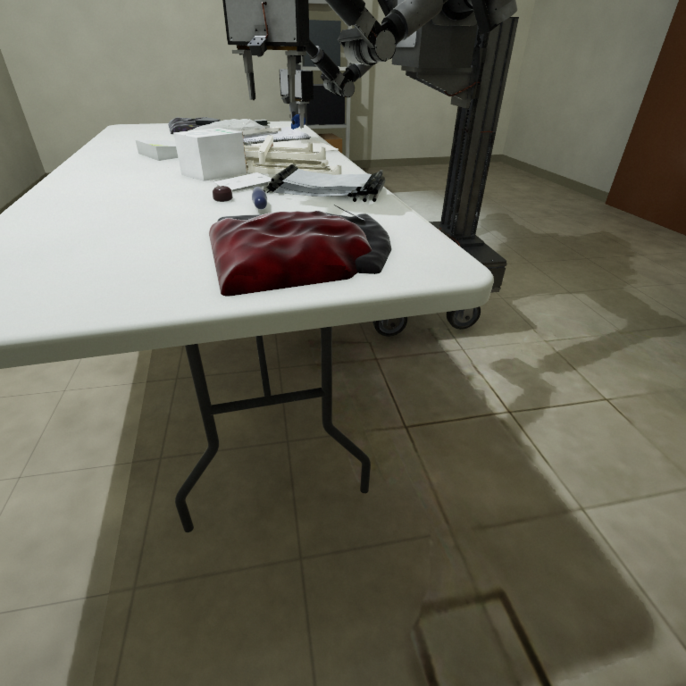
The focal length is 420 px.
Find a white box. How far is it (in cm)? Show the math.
Position in the image: (212, 159)
Opposite edges: (178, 158), (244, 150)
Size in pixels = sqrt((244 - 178)**2 + (158 - 150)**2) = 66 px
Real size ~ 17.6 cm
Depth = focal length * real size / size in pixels = 420 * 17.6 / 66 = 112.0 cm
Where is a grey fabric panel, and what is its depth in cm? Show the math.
Position in the image: (315, 177)
Opposite edges: (277, 173), (378, 180)
Size in pixels = sqrt((378 - 277)**2 + (180 - 173)**2) = 101 px
Real size ~ 25.1 cm
Depth = focal length * real size / size in pixels = 420 * 25.1 / 101 = 104.4 cm
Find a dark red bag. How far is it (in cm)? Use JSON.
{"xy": [288, 247], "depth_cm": 68.1}
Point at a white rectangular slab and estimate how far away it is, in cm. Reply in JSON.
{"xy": [235, 185], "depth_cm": 106.6}
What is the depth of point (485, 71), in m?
1.470
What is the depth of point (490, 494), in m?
1.249
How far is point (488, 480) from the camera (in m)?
1.291
